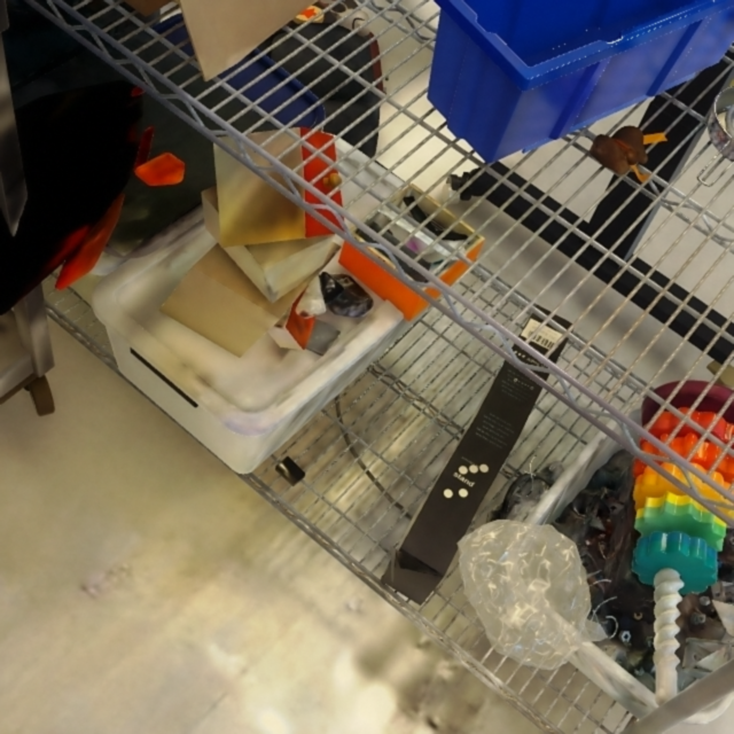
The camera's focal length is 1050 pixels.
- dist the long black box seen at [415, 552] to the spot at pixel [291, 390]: 25 cm
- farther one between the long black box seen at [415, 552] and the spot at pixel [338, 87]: the long black box seen at [415, 552]
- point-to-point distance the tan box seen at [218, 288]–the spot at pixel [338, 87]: 34 cm
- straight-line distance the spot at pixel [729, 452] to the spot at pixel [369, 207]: 76 cm
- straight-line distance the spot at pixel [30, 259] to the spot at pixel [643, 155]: 71 cm
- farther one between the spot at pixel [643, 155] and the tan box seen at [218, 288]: the tan box seen at [218, 288]
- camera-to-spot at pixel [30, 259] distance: 125 cm
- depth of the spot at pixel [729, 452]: 85 cm
